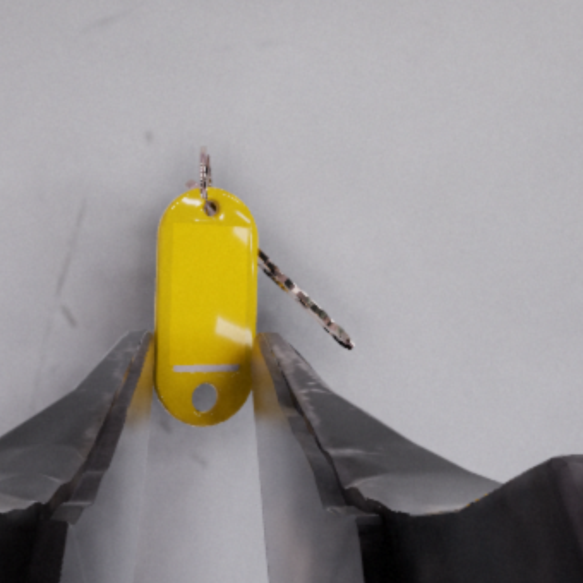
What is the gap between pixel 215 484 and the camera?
0.170 metres

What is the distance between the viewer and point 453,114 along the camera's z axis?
0.611 feet

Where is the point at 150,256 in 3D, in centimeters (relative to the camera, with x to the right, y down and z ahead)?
(-3.4, -0.9, 17.2)

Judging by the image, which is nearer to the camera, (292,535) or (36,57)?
(292,535)

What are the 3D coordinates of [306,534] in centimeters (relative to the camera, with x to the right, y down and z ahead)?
(0.2, 2.8, 8.4)

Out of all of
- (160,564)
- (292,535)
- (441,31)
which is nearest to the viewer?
(292,535)

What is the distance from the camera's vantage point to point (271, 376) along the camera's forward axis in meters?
0.114

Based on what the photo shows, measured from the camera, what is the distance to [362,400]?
0.580 ft

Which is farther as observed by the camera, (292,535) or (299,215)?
(299,215)

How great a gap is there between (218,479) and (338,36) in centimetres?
11.4

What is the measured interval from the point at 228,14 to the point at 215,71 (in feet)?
0.051

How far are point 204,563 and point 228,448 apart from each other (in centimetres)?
2.6

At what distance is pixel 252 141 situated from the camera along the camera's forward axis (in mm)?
178

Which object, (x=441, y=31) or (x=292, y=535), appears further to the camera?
(x=441, y=31)

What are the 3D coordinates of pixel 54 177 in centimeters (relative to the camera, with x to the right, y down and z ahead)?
(-5.8, -2.8, 16.9)

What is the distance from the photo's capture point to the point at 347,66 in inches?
7.20

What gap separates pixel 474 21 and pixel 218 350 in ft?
0.370

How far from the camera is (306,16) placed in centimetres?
18.2

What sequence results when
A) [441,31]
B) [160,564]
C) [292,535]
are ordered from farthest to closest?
[441,31] > [160,564] > [292,535]

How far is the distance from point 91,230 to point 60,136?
0.081 feet

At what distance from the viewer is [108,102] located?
17.3 centimetres

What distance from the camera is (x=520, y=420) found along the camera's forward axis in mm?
182

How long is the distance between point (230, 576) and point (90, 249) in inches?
3.28
